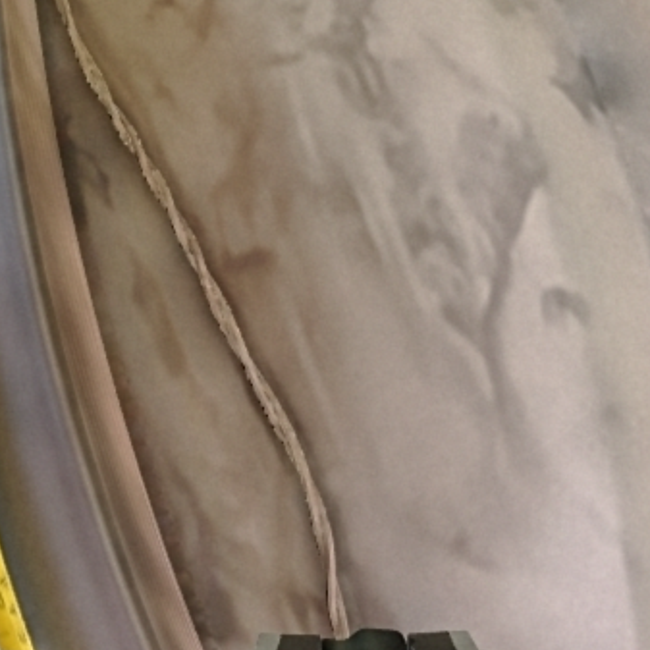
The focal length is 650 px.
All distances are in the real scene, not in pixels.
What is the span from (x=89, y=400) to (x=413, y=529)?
14.4 centimetres

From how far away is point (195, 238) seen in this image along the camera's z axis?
0.278 m

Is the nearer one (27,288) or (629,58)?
(27,288)

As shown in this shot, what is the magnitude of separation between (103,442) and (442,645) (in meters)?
0.140

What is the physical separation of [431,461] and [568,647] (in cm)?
11.5

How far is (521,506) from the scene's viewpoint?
10.63 inches

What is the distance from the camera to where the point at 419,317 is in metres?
0.276

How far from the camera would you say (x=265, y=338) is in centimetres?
27.5

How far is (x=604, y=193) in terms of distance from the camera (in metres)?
0.282

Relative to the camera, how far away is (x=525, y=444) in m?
0.272

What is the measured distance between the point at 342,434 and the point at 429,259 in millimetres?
84

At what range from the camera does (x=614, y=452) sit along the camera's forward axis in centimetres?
27.2

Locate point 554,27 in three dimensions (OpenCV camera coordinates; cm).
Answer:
(11.5, -14.8, 28.8)

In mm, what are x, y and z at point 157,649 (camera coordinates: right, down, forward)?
(-58, 111, 199)

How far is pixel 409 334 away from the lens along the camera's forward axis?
10.85 inches
